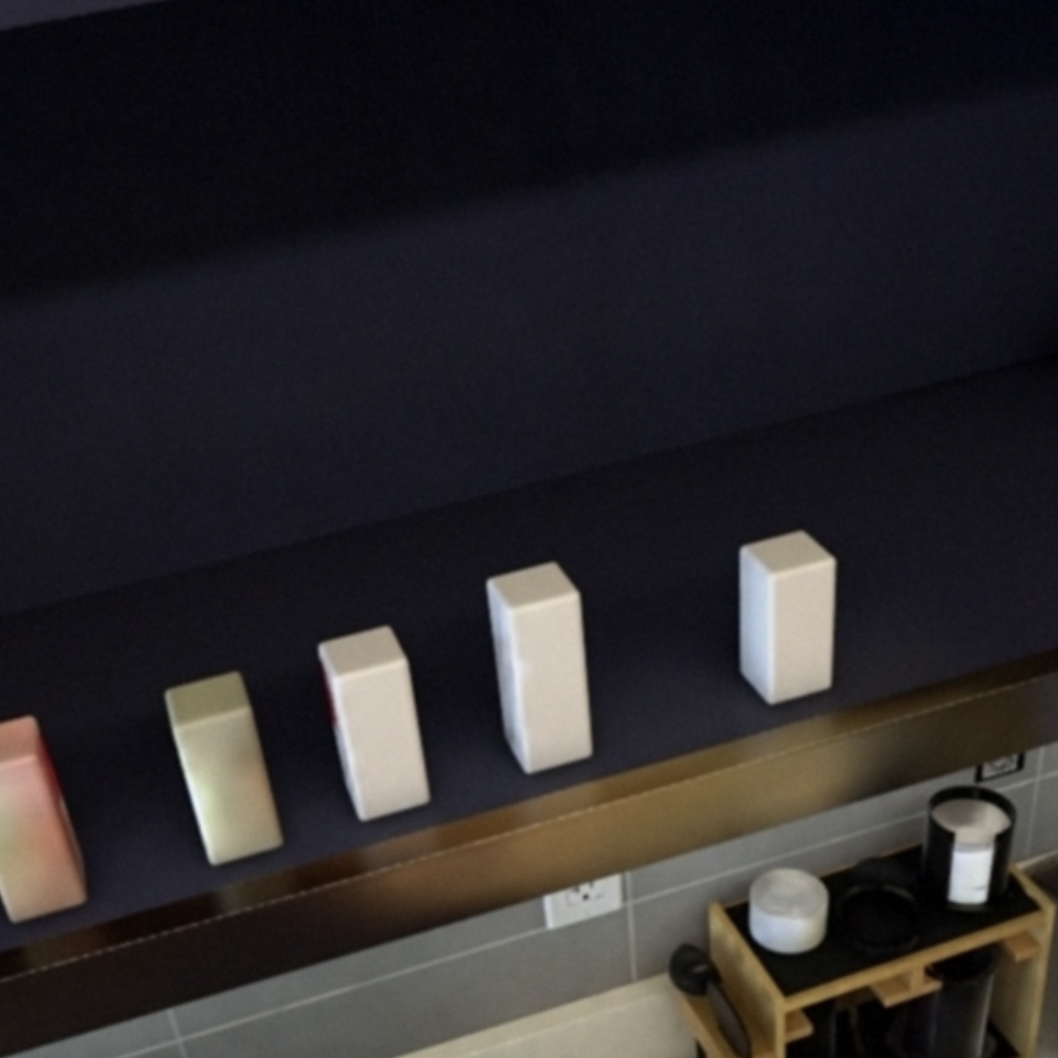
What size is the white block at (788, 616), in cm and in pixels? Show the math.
Real span ≈ 8.5 cm
Edges: (788, 534), (788, 700)
Span in the image = 700 − 534 = 166 px
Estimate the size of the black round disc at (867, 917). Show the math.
Real span ≈ 6.9 cm
Edges: (834, 909), (921, 931)
Span in the image = √((921 − 834)² + (931 − 909)²) = 90 px
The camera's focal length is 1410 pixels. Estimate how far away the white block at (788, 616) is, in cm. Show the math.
Depth = focal length × real span ÷ span in the image = 1410 × 8.5 ÷ 166 = 72.2 cm
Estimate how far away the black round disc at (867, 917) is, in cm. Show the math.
Depth = focal length × real span ÷ span in the image = 1410 × 6.9 ÷ 90 = 108.1 cm
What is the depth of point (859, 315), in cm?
96.4
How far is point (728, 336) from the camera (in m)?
0.94
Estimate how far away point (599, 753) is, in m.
0.71
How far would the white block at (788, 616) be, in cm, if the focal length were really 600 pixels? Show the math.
Depth = focal length × real span ÷ span in the image = 600 × 8.5 ÷ 166 = 30.7 cm
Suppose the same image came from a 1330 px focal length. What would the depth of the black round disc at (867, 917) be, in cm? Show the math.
Depth = focal length × real span ÷ span in the image = 1330 × 6.9 ÷ 90 = 102.0 cm
